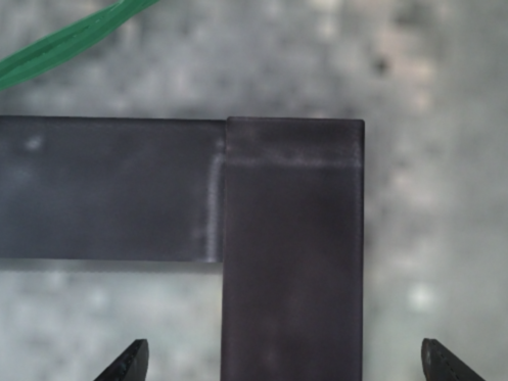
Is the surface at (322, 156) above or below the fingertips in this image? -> above
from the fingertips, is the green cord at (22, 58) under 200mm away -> yes
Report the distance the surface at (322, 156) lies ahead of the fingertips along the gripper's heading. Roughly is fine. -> 2cm
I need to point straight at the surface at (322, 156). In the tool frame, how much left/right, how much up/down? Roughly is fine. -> right: 1cm and up: 4cm
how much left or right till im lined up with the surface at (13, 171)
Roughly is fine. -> left: 7cm
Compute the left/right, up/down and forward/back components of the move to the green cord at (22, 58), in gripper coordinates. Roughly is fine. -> left: 7cm, up: 6cm and forward: 4cm
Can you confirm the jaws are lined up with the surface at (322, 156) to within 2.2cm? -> no
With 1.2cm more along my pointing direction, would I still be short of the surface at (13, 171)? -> yes
